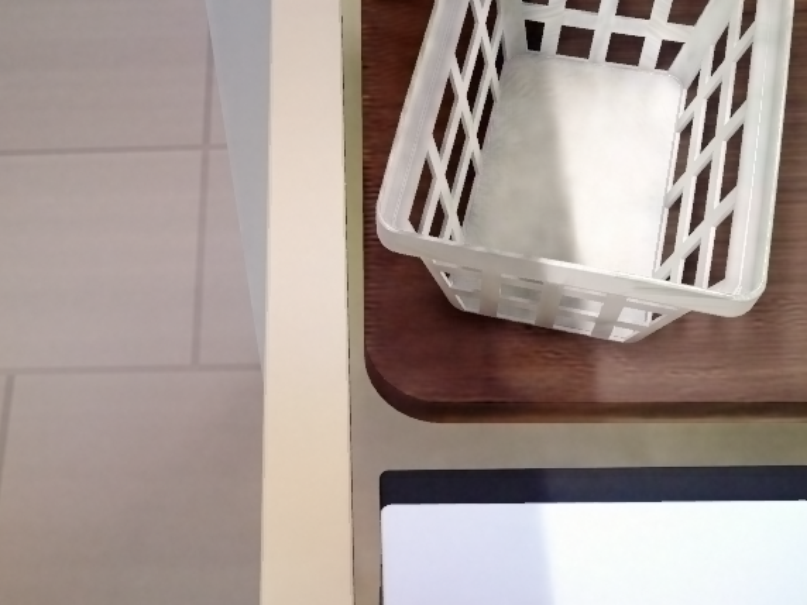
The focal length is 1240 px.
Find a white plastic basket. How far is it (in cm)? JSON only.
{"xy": [577, 172], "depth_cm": 40.7}
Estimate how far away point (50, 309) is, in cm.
141.7
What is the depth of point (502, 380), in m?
0.37
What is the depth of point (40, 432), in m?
1.34
